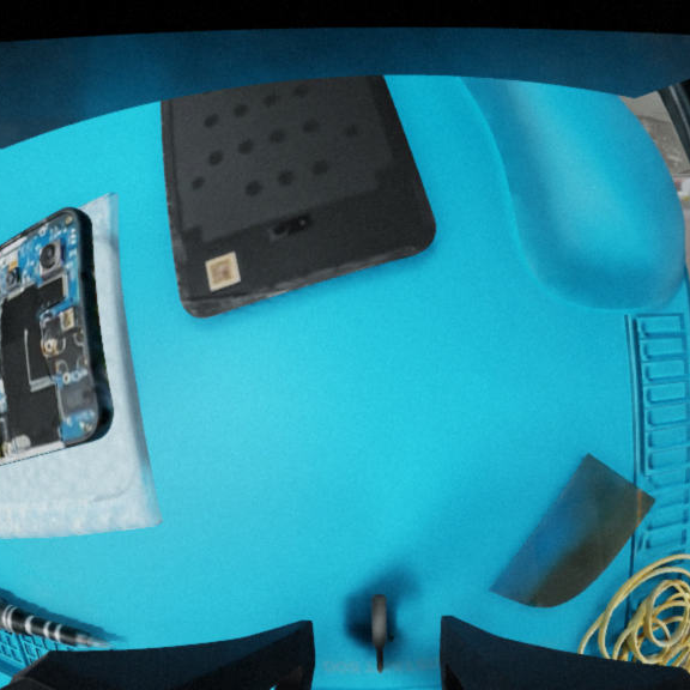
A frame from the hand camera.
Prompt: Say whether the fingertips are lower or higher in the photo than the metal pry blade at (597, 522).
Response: Lower.

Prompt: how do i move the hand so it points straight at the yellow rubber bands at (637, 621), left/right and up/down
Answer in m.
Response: Right by 0.078 m and down by 0.006 m.

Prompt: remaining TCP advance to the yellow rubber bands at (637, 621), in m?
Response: 0.007 m.

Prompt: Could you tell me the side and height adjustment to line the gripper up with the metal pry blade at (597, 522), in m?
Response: Right by 0.062 m and up by 0.027 m.

